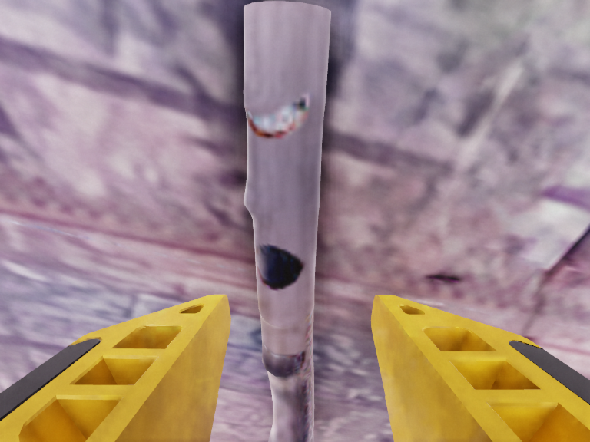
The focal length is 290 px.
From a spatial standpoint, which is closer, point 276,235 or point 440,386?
point 440,386

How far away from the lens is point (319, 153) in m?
0.070

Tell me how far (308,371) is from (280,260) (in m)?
0.054

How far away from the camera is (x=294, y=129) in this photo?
63mm

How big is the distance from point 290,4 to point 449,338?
80mm

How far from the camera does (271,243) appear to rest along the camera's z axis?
3.01 inches

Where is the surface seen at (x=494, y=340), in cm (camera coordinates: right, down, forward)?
(4.3, 2.6, 6.3)

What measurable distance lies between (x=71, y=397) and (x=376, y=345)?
0.077 metres

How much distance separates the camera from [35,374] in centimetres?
5.3

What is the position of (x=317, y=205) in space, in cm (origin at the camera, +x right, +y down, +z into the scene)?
(0.6, -0.4, 7.7)

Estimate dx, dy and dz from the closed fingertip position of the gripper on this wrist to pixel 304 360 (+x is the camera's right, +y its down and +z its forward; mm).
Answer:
(2, 21, 8)

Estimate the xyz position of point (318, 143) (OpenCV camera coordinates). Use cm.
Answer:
(0.6, -1.8, 6.8)

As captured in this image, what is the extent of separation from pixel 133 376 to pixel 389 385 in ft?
0.209

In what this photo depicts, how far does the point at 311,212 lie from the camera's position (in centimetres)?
7.5

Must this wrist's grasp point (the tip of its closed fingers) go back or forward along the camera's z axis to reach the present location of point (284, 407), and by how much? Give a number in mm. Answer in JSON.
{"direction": "forward", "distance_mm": 22}

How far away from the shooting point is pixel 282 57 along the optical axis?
5.6 cm

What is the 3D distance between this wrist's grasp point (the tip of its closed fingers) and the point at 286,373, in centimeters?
2.6

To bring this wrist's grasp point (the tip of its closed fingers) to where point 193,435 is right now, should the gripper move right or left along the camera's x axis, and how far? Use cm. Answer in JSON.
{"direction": "left", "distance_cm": 2.5}

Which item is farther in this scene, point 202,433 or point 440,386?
point 202,433

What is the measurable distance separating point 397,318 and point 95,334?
72 mm

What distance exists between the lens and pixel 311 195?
73 mm

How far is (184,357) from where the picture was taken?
0.199ft

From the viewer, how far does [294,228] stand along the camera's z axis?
0.243ft

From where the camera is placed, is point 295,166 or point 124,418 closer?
point 124,418

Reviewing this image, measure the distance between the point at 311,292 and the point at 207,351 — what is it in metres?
0.033
